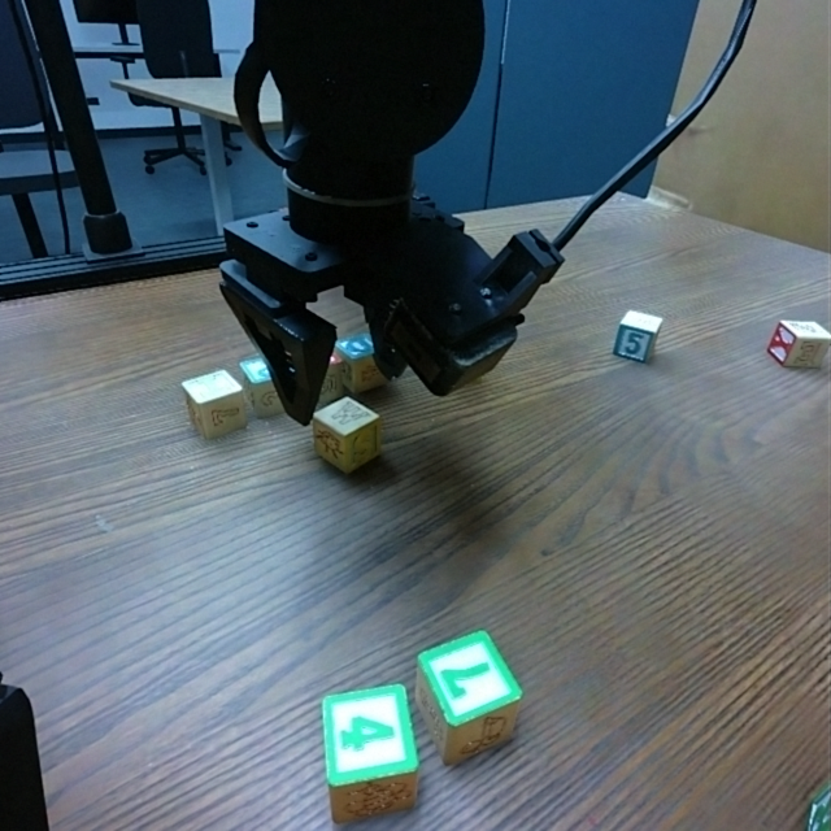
Could you estimate how far the cube near 340,422 is from the camera?
a. 11.6 centimetres
b. 19.8 centimetres
c. 33.7 centimetres
c
Does a 3.2 centimetres opening suffice to grasp the cube near 340,422 across its width?
a. Yes
b. No
b
